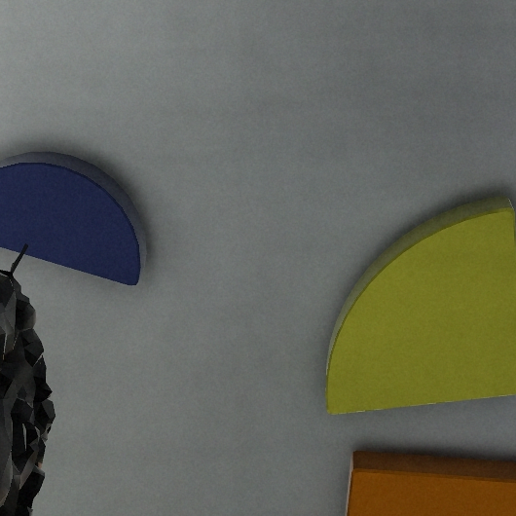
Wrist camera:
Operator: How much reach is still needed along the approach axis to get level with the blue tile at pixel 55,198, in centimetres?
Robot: 5.1 centimeters
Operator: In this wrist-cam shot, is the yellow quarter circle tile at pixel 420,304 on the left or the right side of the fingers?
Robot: right
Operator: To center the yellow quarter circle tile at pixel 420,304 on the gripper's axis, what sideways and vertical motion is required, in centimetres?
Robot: 1.1 centimeters to the right, 2.1 centimeters down
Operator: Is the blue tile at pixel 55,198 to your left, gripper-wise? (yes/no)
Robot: yes
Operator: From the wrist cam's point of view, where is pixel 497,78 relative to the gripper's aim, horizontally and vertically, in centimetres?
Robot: 2.0 centimeters to the right, 0.7 centimeters up
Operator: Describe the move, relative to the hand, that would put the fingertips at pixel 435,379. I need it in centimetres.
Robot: 1.3 centimeters to the right, 3.1 centimeters down, 5.2 centimeters forward
